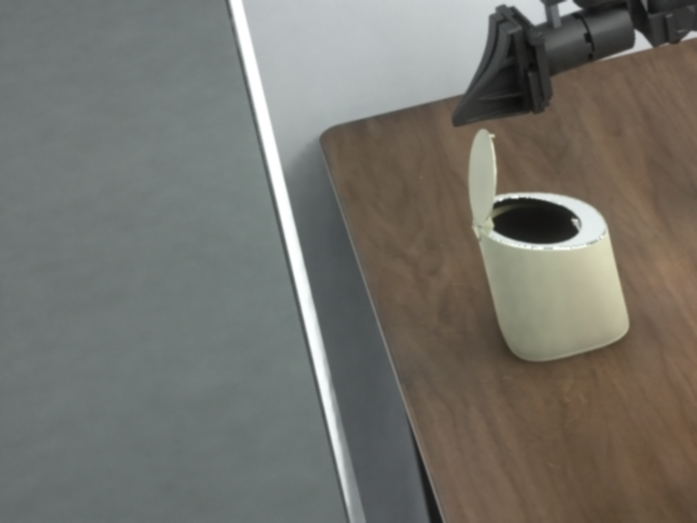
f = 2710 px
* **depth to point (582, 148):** 10.8 feet
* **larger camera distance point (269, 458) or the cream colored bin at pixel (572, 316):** point (269, 458)
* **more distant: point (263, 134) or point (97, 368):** point (97, 368)
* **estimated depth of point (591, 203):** 10.5 feet
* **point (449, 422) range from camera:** 9.4 feet
